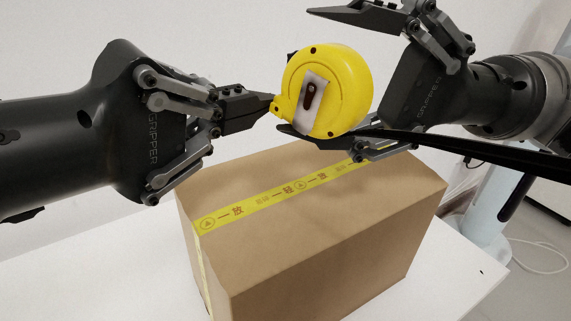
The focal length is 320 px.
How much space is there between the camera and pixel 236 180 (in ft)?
1.09

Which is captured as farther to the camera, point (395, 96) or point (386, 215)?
point (386, 215)

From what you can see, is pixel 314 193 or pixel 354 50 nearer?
pixel 354 50

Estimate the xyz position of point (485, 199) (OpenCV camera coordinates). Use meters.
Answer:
(0.783, 0.151, 1.236)

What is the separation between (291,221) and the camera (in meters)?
0.29

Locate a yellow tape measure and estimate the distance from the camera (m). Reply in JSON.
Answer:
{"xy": [325, 72], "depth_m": 0.191}

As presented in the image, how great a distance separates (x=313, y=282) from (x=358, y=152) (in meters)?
0.13

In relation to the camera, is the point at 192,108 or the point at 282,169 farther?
the point at 282,169

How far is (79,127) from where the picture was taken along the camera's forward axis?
137 millimetres

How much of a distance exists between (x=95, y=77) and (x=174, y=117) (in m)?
0.04

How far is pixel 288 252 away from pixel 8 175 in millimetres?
193

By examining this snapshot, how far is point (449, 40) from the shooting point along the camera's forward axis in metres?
0.21

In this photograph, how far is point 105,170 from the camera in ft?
0.49

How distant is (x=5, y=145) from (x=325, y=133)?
160 mm

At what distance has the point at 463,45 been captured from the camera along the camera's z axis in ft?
0.67

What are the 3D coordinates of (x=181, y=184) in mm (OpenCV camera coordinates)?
(-107, 25, 325)

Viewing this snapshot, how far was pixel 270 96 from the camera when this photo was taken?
9.51 inches

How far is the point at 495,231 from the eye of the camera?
1295 mm
